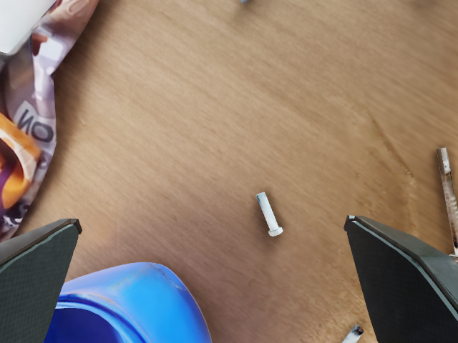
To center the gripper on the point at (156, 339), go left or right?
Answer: left
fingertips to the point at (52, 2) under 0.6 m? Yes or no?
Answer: yes
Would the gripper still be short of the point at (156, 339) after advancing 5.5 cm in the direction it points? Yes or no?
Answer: no
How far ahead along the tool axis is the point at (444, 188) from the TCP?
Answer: ~0.097 m
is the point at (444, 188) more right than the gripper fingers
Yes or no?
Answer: yes
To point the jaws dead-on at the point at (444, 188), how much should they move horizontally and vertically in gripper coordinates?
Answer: right: 0.157 m; down: 0.054 m
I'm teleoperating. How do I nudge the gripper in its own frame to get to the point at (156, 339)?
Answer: left: 0.043 m; down: 0.127 m; forward: 0.031 m
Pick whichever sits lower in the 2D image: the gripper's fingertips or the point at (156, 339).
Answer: the point at (156, 339)
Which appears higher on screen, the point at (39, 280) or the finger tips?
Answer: the finger tips
